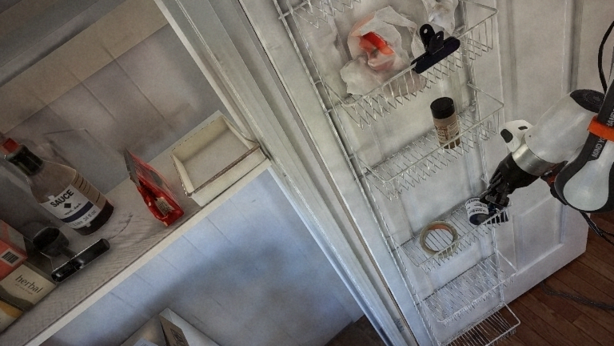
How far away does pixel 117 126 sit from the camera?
0.911 m

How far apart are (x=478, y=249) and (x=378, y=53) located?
2.924 feet

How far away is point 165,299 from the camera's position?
119.9 cm

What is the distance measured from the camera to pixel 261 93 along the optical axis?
0.716 meters

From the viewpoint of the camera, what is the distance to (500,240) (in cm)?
126.5

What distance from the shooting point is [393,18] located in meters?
0.642

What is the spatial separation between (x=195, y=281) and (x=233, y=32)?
839 millimetres

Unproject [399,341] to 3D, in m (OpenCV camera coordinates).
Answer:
(0.344, 0.627, 1.464)

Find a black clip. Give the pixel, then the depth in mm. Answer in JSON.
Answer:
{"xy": [443, 48], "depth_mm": 613}

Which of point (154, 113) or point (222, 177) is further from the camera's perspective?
point (154, 113)

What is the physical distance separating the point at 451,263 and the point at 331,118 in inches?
28.90

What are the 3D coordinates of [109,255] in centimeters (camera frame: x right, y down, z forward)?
(-39.6, 16.6, 79.1)

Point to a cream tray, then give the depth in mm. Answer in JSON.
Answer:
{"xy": [199, 195], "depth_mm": 758}

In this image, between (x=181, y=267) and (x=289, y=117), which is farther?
(x=181, y=267)

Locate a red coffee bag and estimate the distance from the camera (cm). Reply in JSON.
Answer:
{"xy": [154, 191], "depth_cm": 73.5}

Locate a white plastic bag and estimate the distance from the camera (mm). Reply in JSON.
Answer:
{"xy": [377, 39], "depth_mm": 608}

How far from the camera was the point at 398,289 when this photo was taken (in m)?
1.185

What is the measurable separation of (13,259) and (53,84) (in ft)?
1.160

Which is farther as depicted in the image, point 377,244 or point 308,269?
point 308,269

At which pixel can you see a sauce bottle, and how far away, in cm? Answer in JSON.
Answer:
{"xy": [84, 202], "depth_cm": 83.8}

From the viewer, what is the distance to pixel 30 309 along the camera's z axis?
2.550ft

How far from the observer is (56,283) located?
79.7cm
